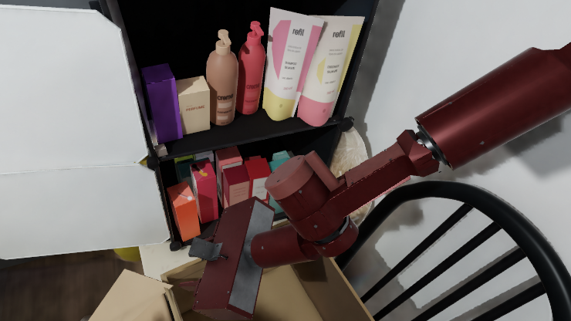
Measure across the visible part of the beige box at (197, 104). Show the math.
Physical size: about 5.9 cm
Endpoints: (179, 107), (209, 103)
Apparent size = sqrt((209 - 179)^2 + (107 - 103)^2) = 30 px
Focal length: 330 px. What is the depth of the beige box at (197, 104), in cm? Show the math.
Distance from the camera = focal length * physical size / apparent size = 330 * 5.9 / 30 = 64.9 cm
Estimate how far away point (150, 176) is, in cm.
66.6
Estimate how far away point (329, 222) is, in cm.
33.1
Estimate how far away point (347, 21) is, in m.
0.58
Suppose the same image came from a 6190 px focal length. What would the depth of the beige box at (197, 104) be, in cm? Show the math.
Distance from the camera = focal length * physical size / apparent size = 6190 * 5.9 / 30 = 1217.4 cm
